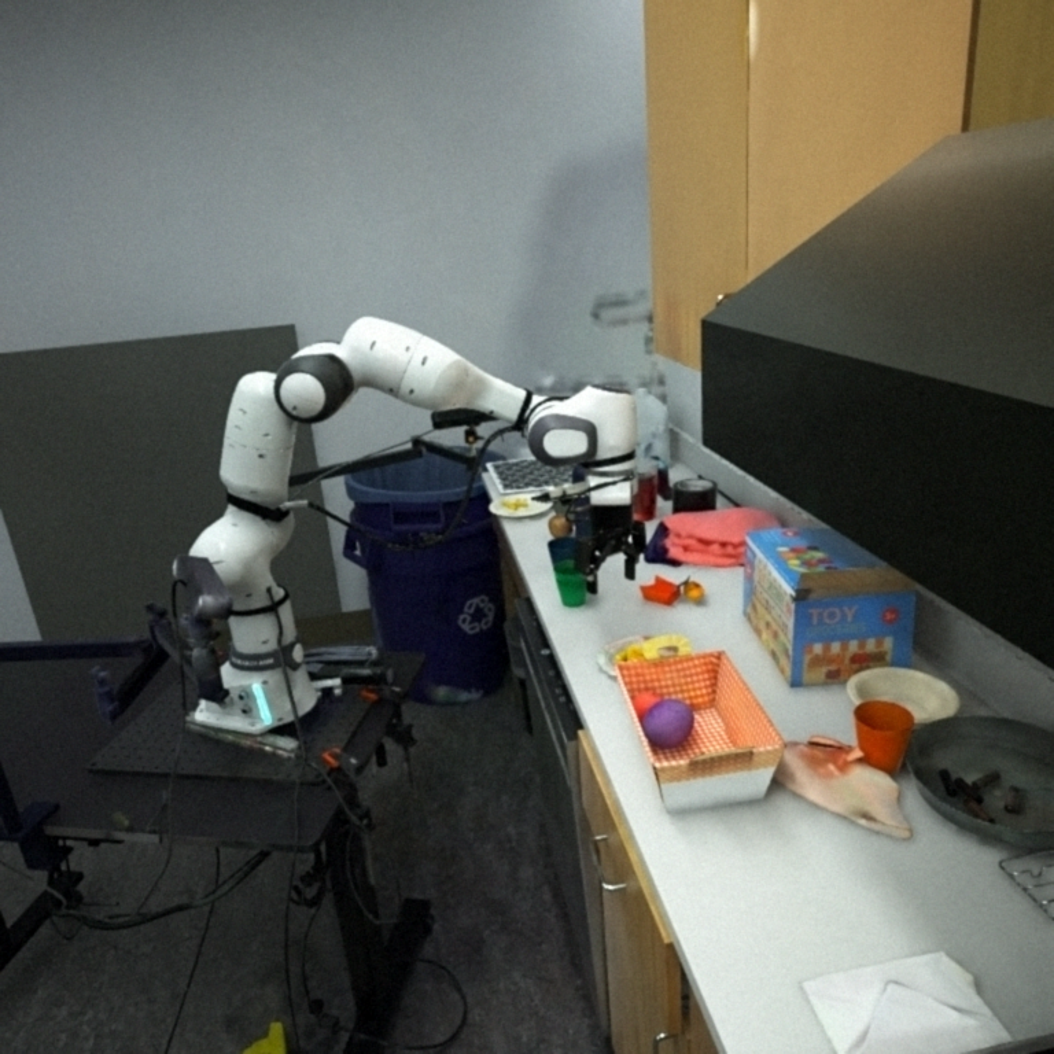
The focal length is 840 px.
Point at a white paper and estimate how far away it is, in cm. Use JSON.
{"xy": [861, 1017], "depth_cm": 82.4}
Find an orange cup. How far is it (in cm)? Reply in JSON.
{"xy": [881, 754], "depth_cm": 114.6}
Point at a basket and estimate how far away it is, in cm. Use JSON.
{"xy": [756, 754], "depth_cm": 108.2}
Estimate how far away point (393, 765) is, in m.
2.750
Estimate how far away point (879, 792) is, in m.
1.116
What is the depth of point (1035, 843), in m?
1.003
